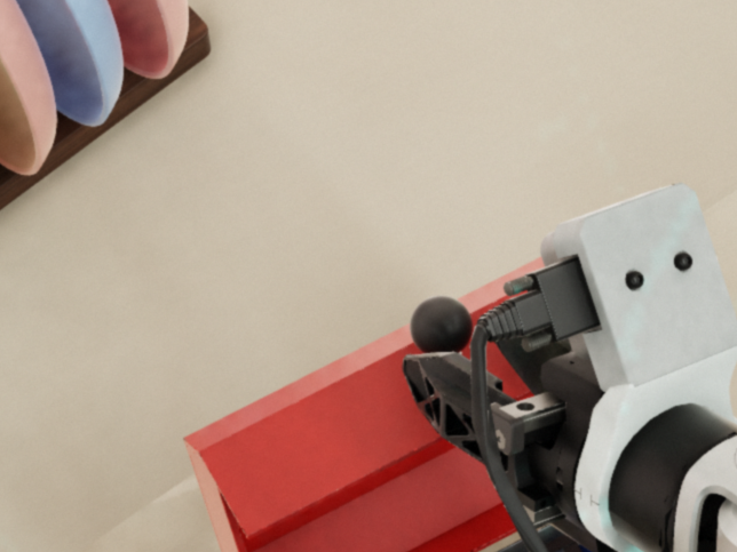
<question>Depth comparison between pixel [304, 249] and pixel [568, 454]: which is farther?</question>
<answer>Pixel [304, 249].</answer>
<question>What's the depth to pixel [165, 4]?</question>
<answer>1.26 m.</answer>
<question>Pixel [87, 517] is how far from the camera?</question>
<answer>1.32 m.</answer>
